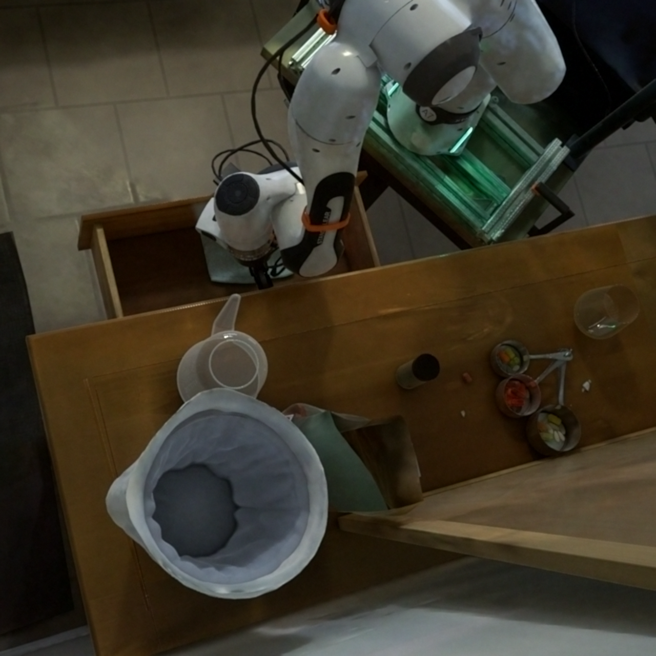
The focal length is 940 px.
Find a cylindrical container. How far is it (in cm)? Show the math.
Position in the image: (412, 382)
Endpoints: (403, 364), (414, 387)
Span in pixels = √((414 - 403)² + (387 - 364)²) = 25 px
True span ≈ 4.1 cm
Depth = focal length × true span / span in pixels = 940 × 4.1 / 25 = 154.2 cm
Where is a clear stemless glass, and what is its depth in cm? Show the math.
Position in the image: (623, 307)
Endpoints: (576, 325), (635, 295)
Span in pixels = √((635 - 576)² + (325 - 295)²) = 66 px
True span ≈ 11.1 cm
Depth = focal length × true span / span in pixels = 940 × 11.1 / 66 = 158.1 cm
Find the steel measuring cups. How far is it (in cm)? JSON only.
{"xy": [570, 419], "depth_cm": 160.7}
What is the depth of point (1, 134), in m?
2.347
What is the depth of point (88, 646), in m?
1.797
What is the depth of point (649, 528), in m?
0.888
